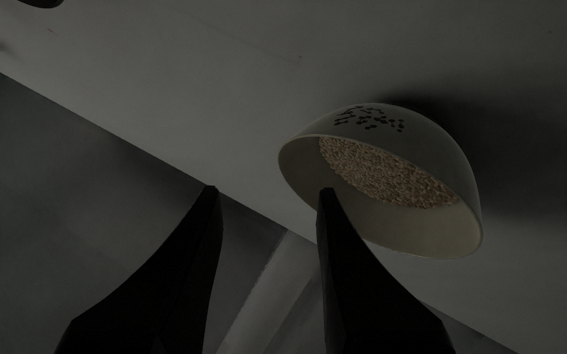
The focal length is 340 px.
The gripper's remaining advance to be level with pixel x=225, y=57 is 15.6 centimeters.
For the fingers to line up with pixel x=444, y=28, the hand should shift 7.9 centimeters to the right.
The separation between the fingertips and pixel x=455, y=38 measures 11.5 centimeters.
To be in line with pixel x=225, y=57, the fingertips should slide 3.8 centimeters to the left.
